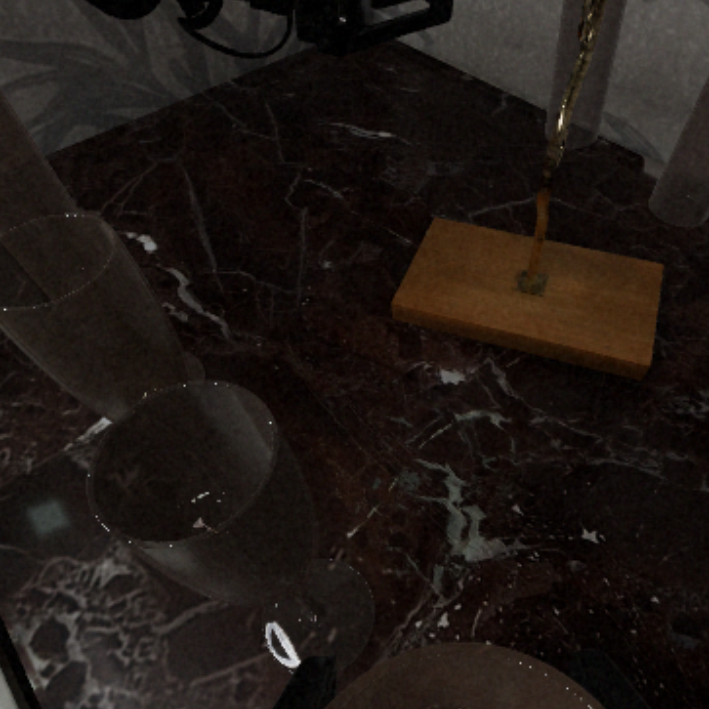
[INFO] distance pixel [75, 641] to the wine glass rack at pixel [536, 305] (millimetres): 392
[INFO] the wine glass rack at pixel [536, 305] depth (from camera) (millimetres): 423
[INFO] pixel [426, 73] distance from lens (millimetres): 727
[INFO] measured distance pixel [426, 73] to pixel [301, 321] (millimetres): 453
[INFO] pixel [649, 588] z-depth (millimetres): 297
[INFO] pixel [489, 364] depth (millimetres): 419
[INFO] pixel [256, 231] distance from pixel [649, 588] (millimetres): 463
